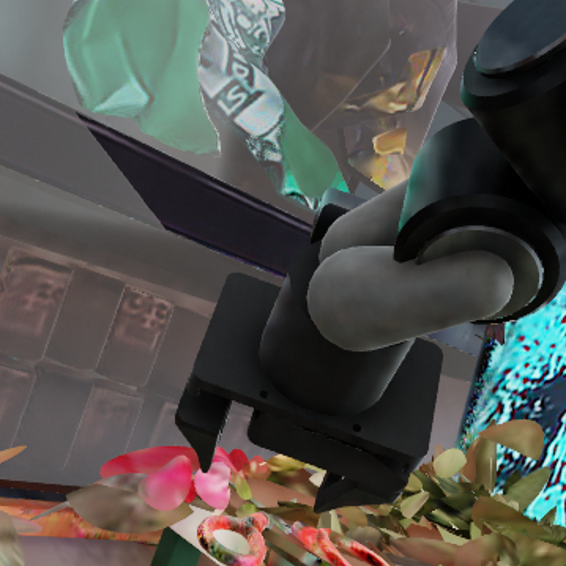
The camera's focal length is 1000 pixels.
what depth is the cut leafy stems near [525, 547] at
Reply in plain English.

The range from the camera to the cut leafy stems near [525, 547] is 67.0 cm.

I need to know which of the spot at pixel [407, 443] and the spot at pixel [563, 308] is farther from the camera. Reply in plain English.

Depth comparison of the spot at pixel [407, 443] and the spot at pixel [563, 308]: the farther is the spot at pixel [563, 308].

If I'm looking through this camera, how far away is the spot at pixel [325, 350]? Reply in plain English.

The spot at pixel [325, 350] has a depth from the camera of 37.9 cm.

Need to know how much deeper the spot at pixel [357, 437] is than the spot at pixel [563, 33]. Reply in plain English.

Behind the spot at pixel [563, 33], at a greater camera distance, sits the spot at pixel [357, 437], by 11.9 cm.

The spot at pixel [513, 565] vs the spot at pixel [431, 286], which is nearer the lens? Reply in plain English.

Of the spot at pixel [513, 565] and the spot at pixel [431, 286], nearest the camera position is the spot at pixel [431, 286].

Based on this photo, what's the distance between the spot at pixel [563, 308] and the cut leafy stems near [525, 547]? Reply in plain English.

The vector from the spot at pixel [563, 308] to the cut leafy stems near [525, 547] has a length of 27.6 cm.

